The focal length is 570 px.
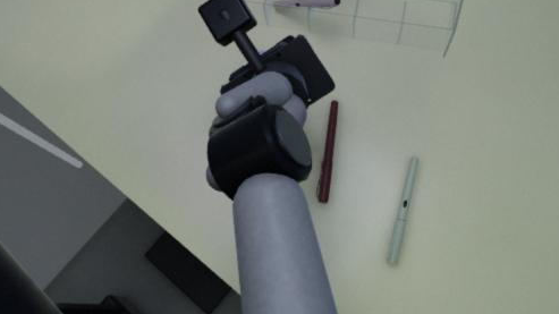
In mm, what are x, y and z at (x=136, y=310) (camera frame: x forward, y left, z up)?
(1246, 307, -329)

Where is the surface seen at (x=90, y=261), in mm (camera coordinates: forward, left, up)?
(1303, 426, -235)

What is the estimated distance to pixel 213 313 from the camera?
4.095 ft

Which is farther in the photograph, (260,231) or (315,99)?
(315,99)

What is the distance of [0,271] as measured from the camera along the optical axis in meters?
0.18

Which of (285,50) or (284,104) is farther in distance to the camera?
(285,50)

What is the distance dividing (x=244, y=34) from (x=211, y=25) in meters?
0.03

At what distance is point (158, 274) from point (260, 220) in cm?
96.2

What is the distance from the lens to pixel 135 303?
1.27 metres

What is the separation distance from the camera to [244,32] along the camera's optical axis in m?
0.54

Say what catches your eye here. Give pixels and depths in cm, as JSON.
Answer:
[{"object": "dark red fountain pen", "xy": [327, 171], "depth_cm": 73.9}, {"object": "pale grey-green fountain pen", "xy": [396, 245], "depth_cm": 70.7}]

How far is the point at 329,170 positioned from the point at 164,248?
66.0 cm

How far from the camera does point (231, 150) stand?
410 mm

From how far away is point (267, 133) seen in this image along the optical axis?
1.307ft

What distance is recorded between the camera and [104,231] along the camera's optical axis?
4.328 ft

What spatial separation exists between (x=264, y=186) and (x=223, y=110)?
10.5cm

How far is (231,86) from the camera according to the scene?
1.888 ft

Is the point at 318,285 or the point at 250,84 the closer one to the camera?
the point at 318,285
